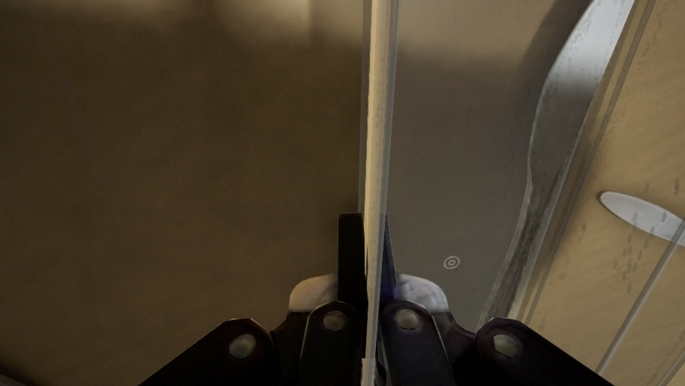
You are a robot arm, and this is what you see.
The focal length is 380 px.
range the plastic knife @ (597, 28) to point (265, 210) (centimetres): 11
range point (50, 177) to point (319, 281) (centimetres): 9
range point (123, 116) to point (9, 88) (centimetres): 3
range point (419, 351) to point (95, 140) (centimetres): 11
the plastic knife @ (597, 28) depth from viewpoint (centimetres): 9
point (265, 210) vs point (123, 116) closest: point (123, 116)
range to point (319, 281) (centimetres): 10
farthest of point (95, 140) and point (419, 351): point (95, 140)
